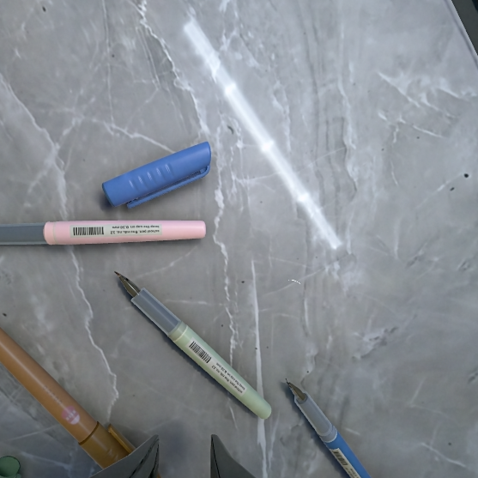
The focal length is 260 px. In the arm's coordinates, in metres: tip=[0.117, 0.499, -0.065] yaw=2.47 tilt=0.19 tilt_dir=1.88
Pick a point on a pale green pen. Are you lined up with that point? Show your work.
Pale green pen: at (149, 309)
Where the gripper would land: (184, 411)
Error right in the image ~ -0.019 m
Error up in the image ~ 0.068 m
Image right, in the arm's axes = (cos(yaw), sin(yaw)) = (cos(2.47), sin(2.47)) = (-0.783, 0.622)
Image up, in the arm's axes = (-sin(yaw), cos(yaw)) = (-0.622, -0.783)
Move = error right * image right + error up * image up = -0.019 * (-0.783, 0.622) + 0.068 * (-0.622, -0.783) = (-0.027, -0.065) m
New position = tip + move = (0.117, 0.499) + (-0.027, -0.065) = (0.090, 0.434) m
Distance to move = sqrt((-0.027)**2 + (-0.065)**2) = 0.070 m
Lined up (within 0.02 m)? 0.070 >= 0.02, so no
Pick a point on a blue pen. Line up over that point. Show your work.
Blue pen: at (301, 396)
Where the gripper would land: (184, 411)
Error right in the image ~ 0.073 m
Error up in the image ~ 0.008 m
Image right, in the arm's axes = (cos(yaw), sin(yaw)) = (cos(2.47), sin(2.47)) = (-0.783, 0.622)
Image up, in the arm's axes = (-sin(yaw), cos(yaw)) = (-0.622, -0.783)
Move = error right * image right + error up * image up = 0.073 * (-0.783, 0.622) + 0.008 * (-0.622, -0.783) = (-0.062, 0.039) m
New position = tip + move = (0.117, 0.499) + (-0.062, 0.039) = (0.055, 0.538) m
Distance to move = sqrt((-0.062)**2 + 0.039**2) = 0.073 m
Lined up to begin with (within 0.02 m)? 0.073 >= 0.02, so no
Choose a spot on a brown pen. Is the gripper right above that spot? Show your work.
Brown pen: at (69, 408)
Where the gripper would land: (184, 411)
Error right in the image ~ -0.062 m
Error up in the image ~ 0.015 m
Image right, in the arm's axes = (cos(yaw), sin(yaw)) = (cos(2.47), sin(2.47)) = (-0.783, 0.622)
Image up, in the arm's axes = (-sin(yaw), cos(yaw)) = (-0.622, -0.783)
Move = error right * image right + error up * image up = -0.062 * (-0.783, 0.622) + 0.015 * (-0.622, -0.783) = (0.039, -0.050) m
New position = tip + move = (0.117, 0.499) + (0.039, -0.050) = (0.156, 0.449) m
Distance to move = sqrt(0.039**2 + (-0.050)**2) = 0.063 m
Lined up (within 0.02 m)? 0.063 >= 0.02, so no
